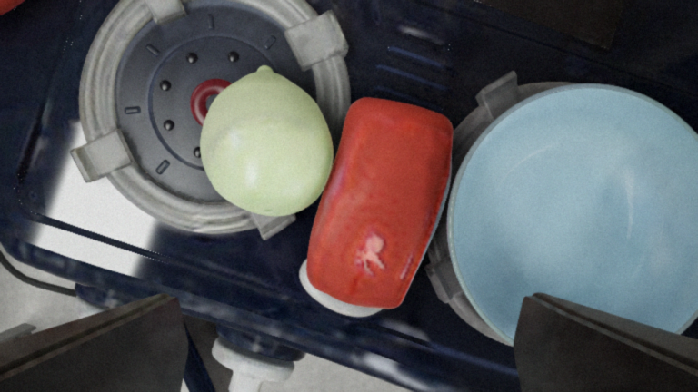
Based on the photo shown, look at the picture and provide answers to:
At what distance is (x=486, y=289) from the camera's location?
0.709 ft

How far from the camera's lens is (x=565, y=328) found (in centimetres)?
8.5

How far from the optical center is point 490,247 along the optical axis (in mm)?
221

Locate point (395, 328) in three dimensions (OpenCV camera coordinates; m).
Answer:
(0.014, 0.039, 0.227)

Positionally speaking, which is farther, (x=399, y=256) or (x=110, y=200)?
(x=110, y=200)

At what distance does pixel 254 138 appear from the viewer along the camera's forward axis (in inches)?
7.29

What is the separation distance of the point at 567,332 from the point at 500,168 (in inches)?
5.46

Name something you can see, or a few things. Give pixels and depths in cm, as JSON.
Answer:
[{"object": "light green round fruit toy", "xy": [287, 135], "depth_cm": 18.7}]

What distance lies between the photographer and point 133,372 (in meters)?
0.08

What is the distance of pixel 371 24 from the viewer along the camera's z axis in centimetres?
22.7

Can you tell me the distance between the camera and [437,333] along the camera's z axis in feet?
0.74

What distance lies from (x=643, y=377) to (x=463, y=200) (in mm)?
151

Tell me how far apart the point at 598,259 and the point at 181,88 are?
131 millimetres

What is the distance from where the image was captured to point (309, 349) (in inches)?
9.06

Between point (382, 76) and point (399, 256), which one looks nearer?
point (399, 256)

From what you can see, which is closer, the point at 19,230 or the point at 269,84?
the point at 269,84

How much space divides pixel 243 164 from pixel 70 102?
0.07 m

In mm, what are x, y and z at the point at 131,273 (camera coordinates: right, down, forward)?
(-64, 23, 226)
